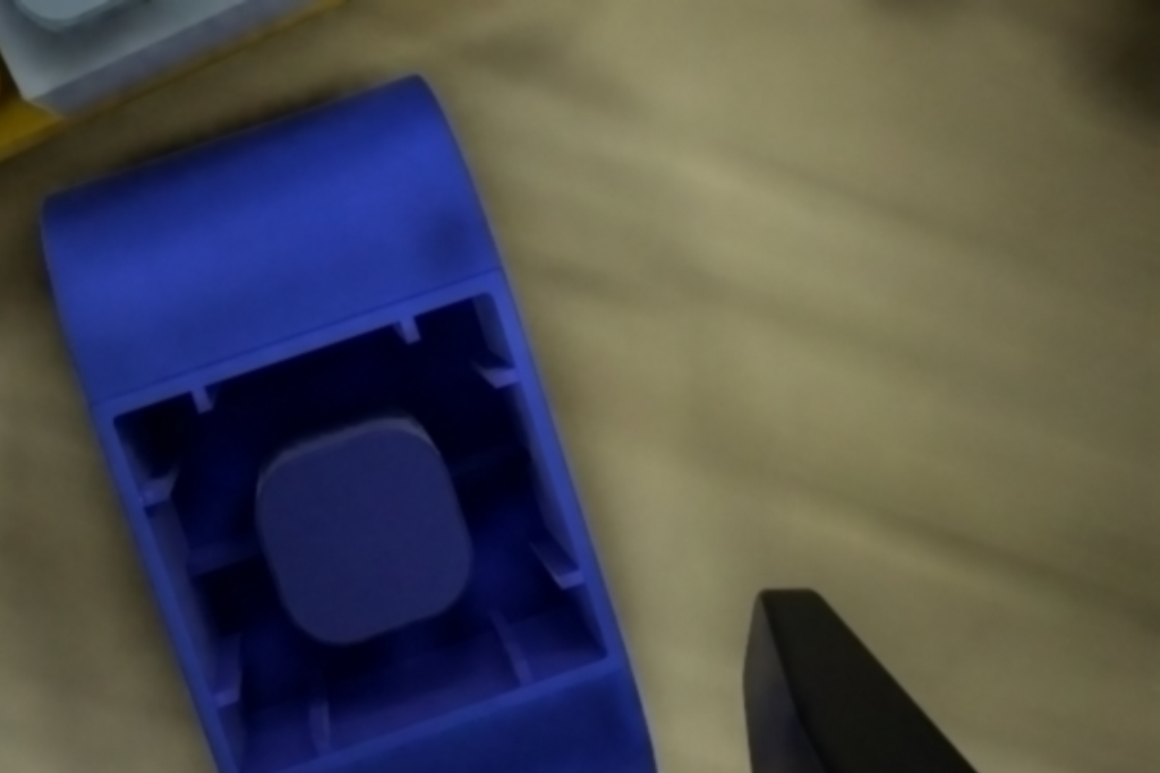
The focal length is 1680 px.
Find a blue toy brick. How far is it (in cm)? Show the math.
Location: (314, 269)
Endpoints: (143, 563), (555, 429)
Span in pixels = √((555 − 143)² + (563 − 429)²) = 433 px
Physical span ≈ 3.2 cm
Distance = focal length × physical span / span in pixels = 1680 × 3.2 / 433 = 12.4 cm
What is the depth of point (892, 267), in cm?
15.0
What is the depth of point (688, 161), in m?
0.147
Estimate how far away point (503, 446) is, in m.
0.140
